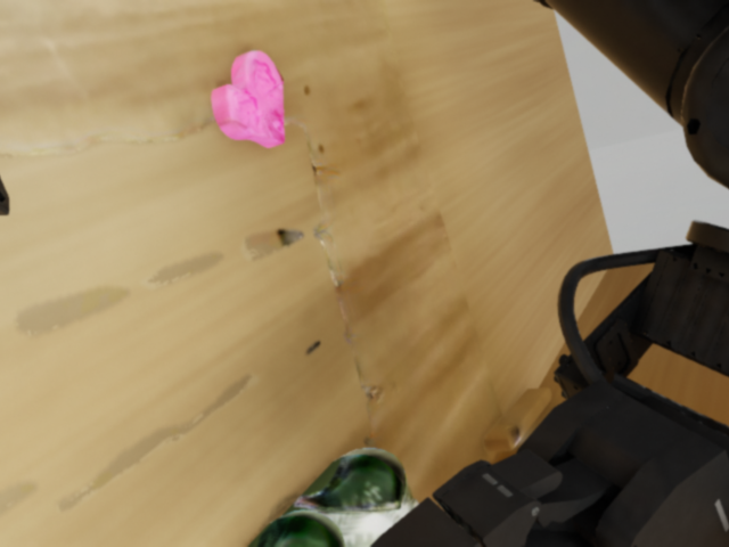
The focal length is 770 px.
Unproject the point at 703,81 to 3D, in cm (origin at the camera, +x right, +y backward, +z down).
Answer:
(13.5, -31.2, -7.6)

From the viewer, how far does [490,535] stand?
232mm

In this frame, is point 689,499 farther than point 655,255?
No

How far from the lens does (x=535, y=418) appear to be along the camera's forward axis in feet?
2.382

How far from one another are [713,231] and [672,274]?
0.102 feet

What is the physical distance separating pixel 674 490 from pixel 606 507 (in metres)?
0.026

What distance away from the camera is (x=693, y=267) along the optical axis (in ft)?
1.113

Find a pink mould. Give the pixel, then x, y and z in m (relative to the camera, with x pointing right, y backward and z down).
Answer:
[257,103], at (-0.063, -0.455, -0.100)

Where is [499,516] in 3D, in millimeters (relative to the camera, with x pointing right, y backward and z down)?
(41, -235, 73)

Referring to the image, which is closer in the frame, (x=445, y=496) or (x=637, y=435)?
(x=445, y=496)

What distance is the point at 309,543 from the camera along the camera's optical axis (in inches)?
15.60

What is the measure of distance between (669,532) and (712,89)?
17.0cm

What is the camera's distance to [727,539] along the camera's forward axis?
11.46 inches

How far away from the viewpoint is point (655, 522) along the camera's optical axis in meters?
0.255

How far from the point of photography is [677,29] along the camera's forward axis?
344 mm

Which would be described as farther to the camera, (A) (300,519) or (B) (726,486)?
(A) (300,519)

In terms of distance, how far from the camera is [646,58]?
362 mm
